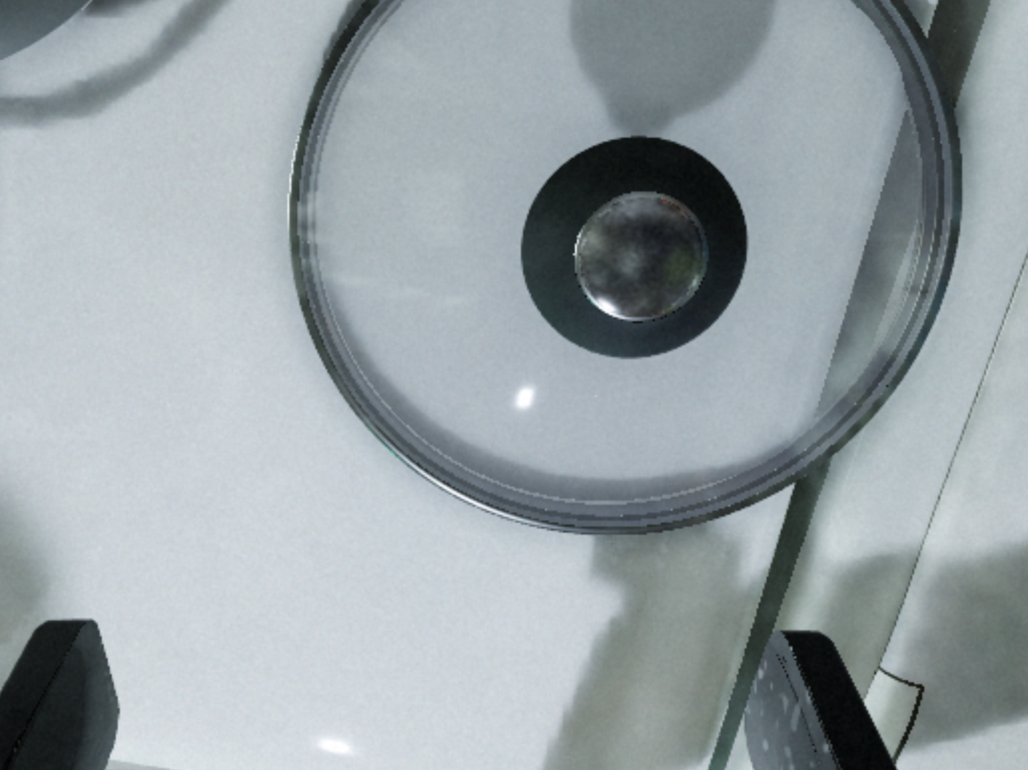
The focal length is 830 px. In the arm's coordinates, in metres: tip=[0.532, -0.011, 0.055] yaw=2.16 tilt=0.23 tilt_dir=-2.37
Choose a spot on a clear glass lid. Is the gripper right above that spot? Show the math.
Clear glass lid: at (699, 168)
Spot straight below the gripper: (450, 365)
Gap right in the picture ≈ 0.058 m
Gap up in the picture ≈ 0.058 m
Picture right, in the arm's axes = (cos(yaw), sin(yaw)) = (cos(2.16), sin(2.16)) = (-0.556, 0.831)
Picture up, in the arm's axes = (-sin(yaw), cos(yaw)) = (-0.831, -0.556)
Move = gap right · picture right + gap up · picture up = 0.058 · (-0.556, 0.831) + 0.058 · (-0.831, -0.556) = (-0.080, 0.016) m
Goal = tip + move = (0.532, -0.011) + (-0.080, 0.016) = (0.452, 0.005) m
Length of the move = √((-0.080)² + 0.016²) = 0.082 m
Lined up (within 0.02 m)? 0.082 ≥ 0.02, so no
